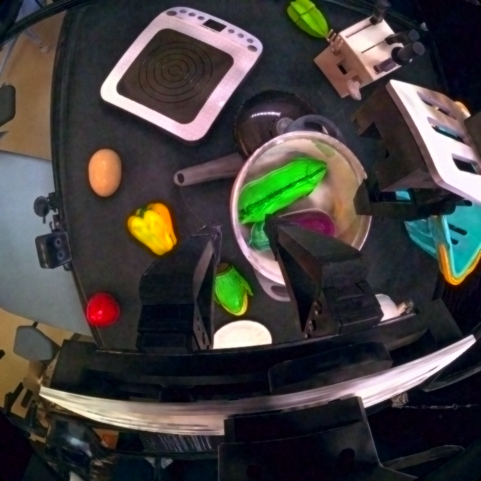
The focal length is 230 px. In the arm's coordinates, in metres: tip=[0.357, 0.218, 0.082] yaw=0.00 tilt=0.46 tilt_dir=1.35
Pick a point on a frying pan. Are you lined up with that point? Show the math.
Frying pan: pixel (208, 173)
Going straight down, the gripper lands at: (232, 213)
Error right in the picture ≈ -0.015 m
Error up in the picture ≈ 0.039 m
Picture right, in the arm's axes = (cos(yaw), sin(yaw)) = (cos(0.00), sin(0.00)) = (1.000, 0.000)
Picture up, in the arm's axes = (-sin(yaw), cos(yaw)) = (0.000, 1.000)
Move = error right * picture right + error up * picture up = -0.015 * (1.000, 0.000) + 0.039 * (0.000, 1.000) = (-0.015, 0.039) m
Goal = tip + move = (0.357, 0.218) + (-0.015, 0.039) = (0.342, 0.257) m
Distance to move = sqrt((-0.015)^2 + 0.039^2) = 0.042 m
Lined up (within 0.02 m)? 0.042 >= 0.02, so no
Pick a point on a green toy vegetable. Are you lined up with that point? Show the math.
Green toy vegetable: pixel (314, 23)
Going straight down, the gripper lands at: (232, 213)
Error right in the picture ≈ 0.153 m
Error up in the picture ≈ 0.276 m
Picture right, in the arm's axes = (cos(yaw), sin(yaw)) = (cos(0.00), sin(0.00)) = (1.000, 0.000)
Picture up, in the arm's axes = (-sin(yaw), cos(yaw)) = (0.000, 1.000)
Move = error right * picture right + error up * picture up = 0.153 * (1.000, 0.000) + 0.276 * (0.000, 1.000) = (0.153, 0.276) m
Goal = tip + move = (0.357, 0.218) + (0.153, 0.276) = (0.510, 0.494) m
Distance to move = sqrt(0.153^2 + 0.276^2) = 0.316 m
Lined up (within 0.02 m)? 0.316 >= 0.02, so no
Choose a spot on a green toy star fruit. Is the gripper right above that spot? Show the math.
Green toy star fruit: pixel (300, 9)
Going straight down, the gripper lands at: (232, 213)
Error right in the picture ≈ 0.129 m
Error up in the picture ≈ 0.294 m
Picture right, in the arm's axes = (cos(yaw), sin(yaw)) = (cos(0.00), sin(0.00)) = (1.000, 0.000)
Picture up, in the arm's axes = (-sin(yaw), cos(yaw)) = (0.000, 1.000)
Move = error right * picture right + error up * picture up = 0.129 * (1.000, 0.000) + 0.294 * (0.000, 1.000) = (0.129, 0.294) m
Goal = tip + move = (0.357, 0.218) + (0.129, 0.294) = (0.486, 0.512) m
Distance to move = sqrt(0.129^2 + 0.294^2) = 0.321 m
Lined up (within 0.02 m)? 0.321 >= 0.02, so no
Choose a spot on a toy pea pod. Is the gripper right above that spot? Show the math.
Toy pea pod: pixel (302, 169)
Going straight down, the gripper lands at: (232, 213)
Error right in the picture ≈ 0.060 m
Error up in the picture ≈ 0.034 m
Picture right, in the arm's axes = (cos(yaw), sin(yaw)) = (cos(0.00), sin(0.00)) = (1.000, 0.000)
Picture up, in the arm's axes = (-sin(yaw), cos(yaw)) = (0.000, 1.000)
Move = error right * picture right + error up * picture up = 0.060 * (1.000, 0.000) + 0.034 * (0.000, 1.000) = (0.060, 0.034) m
Goal = tip + move = (0.357, 0.218) + (0.060, 0.034) = (0.417, 0.252) m
Distance to move = sqrt(0.060^2 + 0.034^2) = 0.069 m
Lined up (within 0.02 m)? 0.069 >= 0.02, so no
